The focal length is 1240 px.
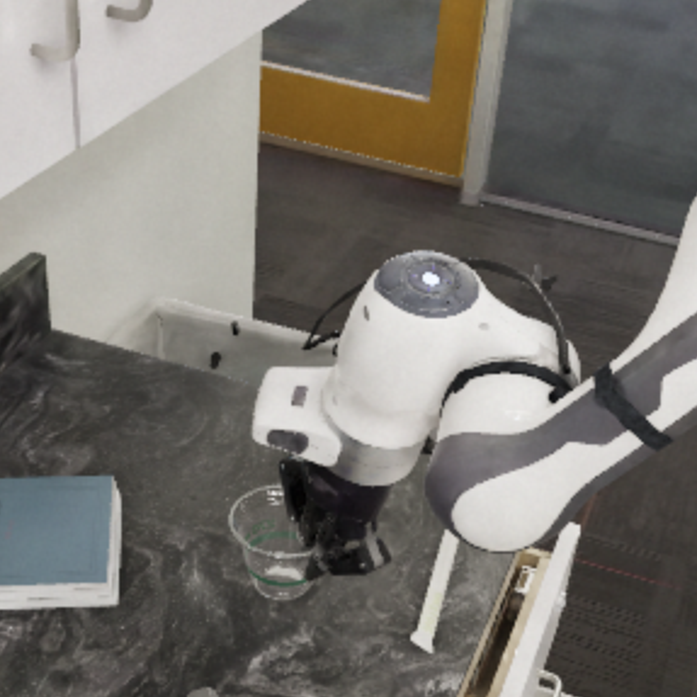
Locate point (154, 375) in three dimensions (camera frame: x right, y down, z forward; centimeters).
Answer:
(-21.7, 3.2, 141.0)

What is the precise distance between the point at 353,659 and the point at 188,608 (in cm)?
15.6

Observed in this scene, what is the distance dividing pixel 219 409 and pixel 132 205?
0.388 metres

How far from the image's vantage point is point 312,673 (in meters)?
1.042

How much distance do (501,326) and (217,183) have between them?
1.085 metres

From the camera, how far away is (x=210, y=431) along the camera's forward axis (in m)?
1.327

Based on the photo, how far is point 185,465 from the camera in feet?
4.181

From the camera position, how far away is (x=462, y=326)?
32.65 inches

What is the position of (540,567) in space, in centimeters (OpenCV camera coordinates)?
(20.2, 23.0, 128.5)

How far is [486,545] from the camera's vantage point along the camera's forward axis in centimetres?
81.8

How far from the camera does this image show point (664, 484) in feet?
8.964

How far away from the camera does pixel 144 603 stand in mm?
1101

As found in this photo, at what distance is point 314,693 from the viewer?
1.024 m

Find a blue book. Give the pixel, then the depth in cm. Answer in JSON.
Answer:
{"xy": [13, 520], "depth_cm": 114.2}
